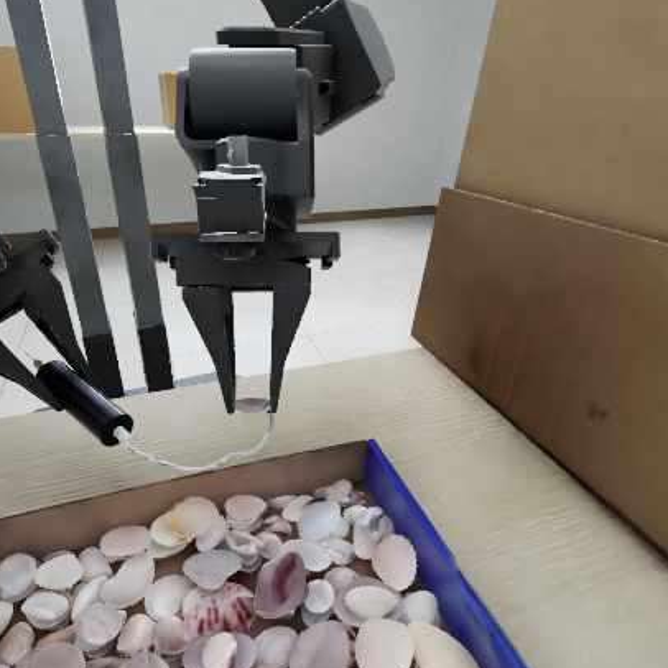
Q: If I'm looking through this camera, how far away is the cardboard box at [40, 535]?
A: Looking through the camera, the cardboard box at [40, 535] is about 264mm away.
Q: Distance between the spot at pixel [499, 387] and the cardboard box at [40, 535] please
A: The cardboard box at [40, 535] lies at a distance from the spot at pixel [499, 387] of about 365mm.
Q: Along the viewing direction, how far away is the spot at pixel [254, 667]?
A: The spot at pixel [254, 667] lies at roughly 229mm from the camera.
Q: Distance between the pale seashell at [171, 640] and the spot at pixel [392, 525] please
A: The actual distance between the pale seashell at [171, 640] and the spot at pixel [392, 525] is close to 143mm.
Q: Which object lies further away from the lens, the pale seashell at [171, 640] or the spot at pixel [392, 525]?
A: Seen from the camera, of the pale seashell at [171, 640] and the spot at pixel [392, 525] the further one is the spot at pixel [392, 525].
